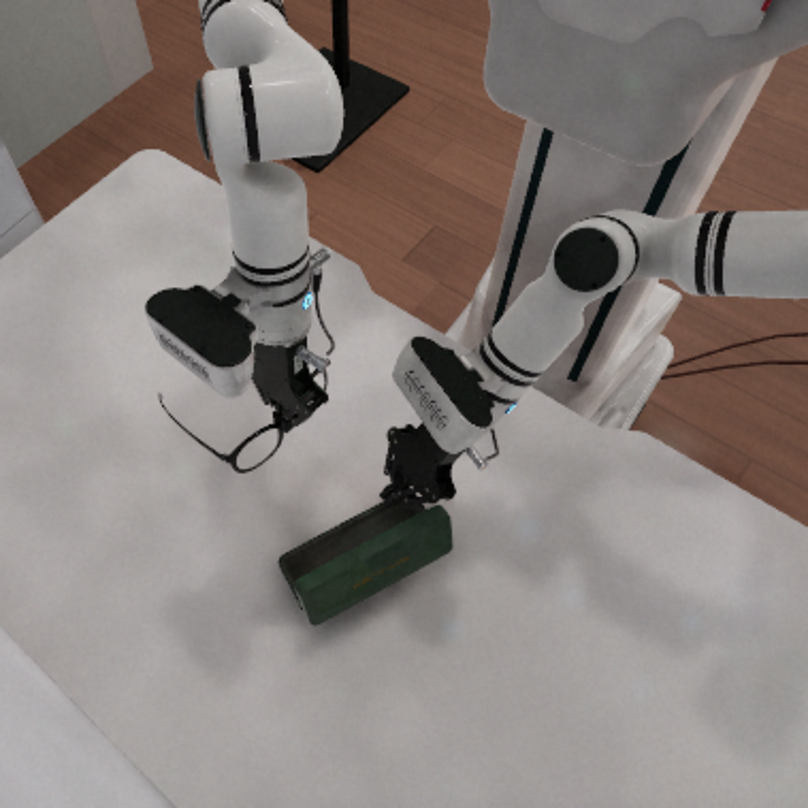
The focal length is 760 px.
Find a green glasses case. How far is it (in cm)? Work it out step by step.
Position in the image: (369, 557)
Opposite edges: (292, 594), (445, 511)
Size in the image = sqrt((445 - 292)**2 + (594 - 511)**2) = 174 px
Physical size ~ 16.2 cm
Depth = focal length * physical size / size in the image = 760 * 16.2 / 174 = 70.8 cm
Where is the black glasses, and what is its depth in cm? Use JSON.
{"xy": [241, 455], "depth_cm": 72.9}
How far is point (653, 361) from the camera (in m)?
1.454
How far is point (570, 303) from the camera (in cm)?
58.3
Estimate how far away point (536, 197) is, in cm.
101.8
